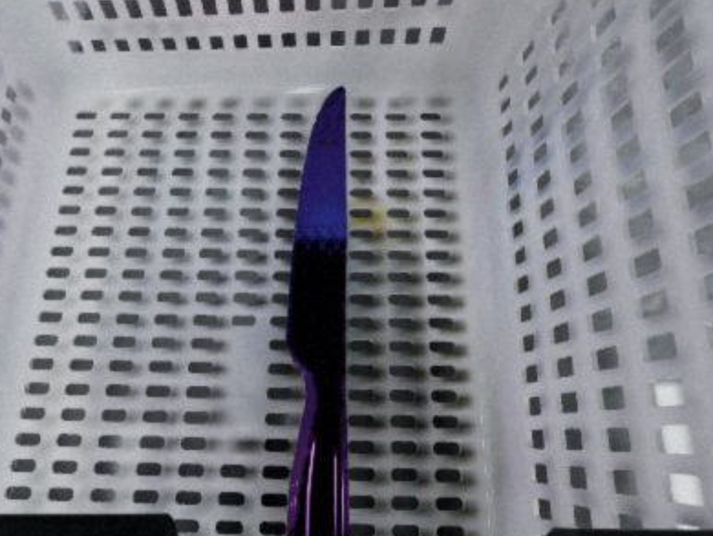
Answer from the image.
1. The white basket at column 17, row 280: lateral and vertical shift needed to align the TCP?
Left 4.8 inches; up 2.4 inches
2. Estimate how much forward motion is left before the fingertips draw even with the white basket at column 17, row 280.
2.7 inches
